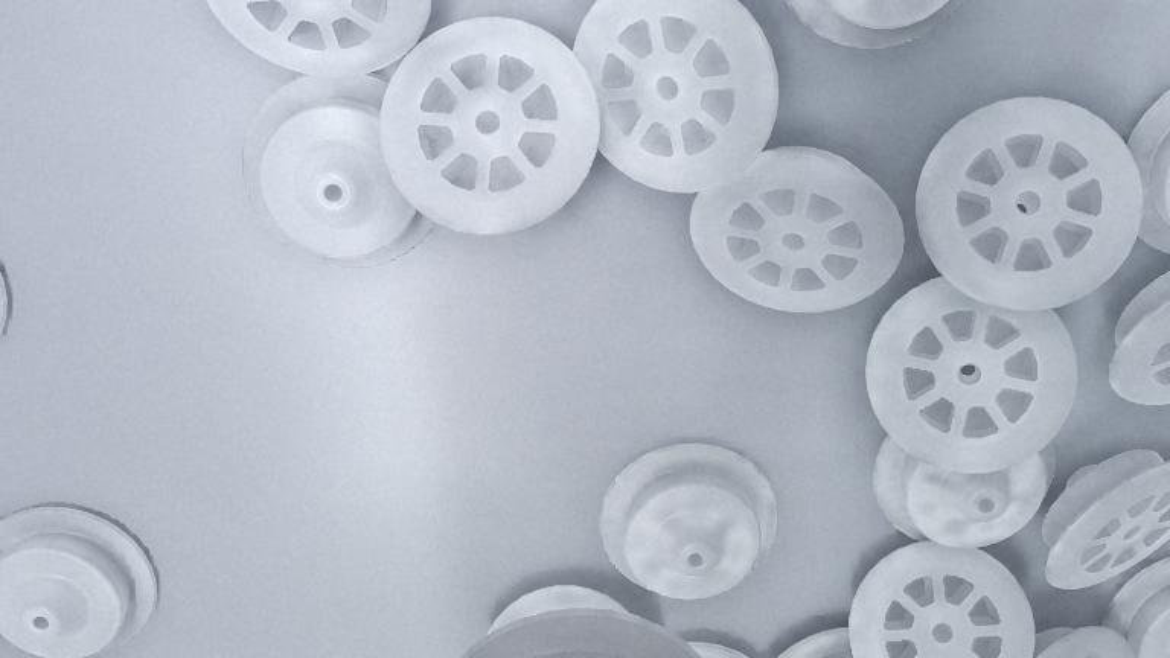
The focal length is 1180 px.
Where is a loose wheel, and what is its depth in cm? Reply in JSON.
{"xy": [698, 541], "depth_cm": 17.6}
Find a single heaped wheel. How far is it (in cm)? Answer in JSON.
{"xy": [1128, 485], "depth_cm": 16.7}
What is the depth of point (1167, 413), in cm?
18.1
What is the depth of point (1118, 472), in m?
0.172
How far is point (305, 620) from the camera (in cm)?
19.4
